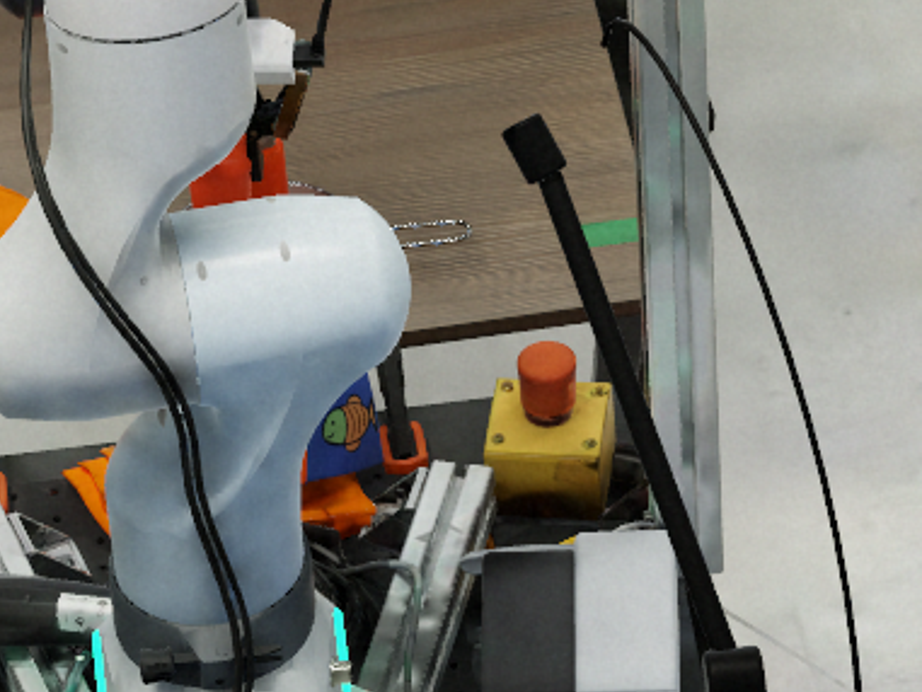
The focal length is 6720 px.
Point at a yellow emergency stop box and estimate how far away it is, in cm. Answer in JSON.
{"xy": [565, 427], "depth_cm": 417.3}
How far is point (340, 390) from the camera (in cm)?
377.6
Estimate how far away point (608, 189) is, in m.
4.437
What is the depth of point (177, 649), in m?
3.860
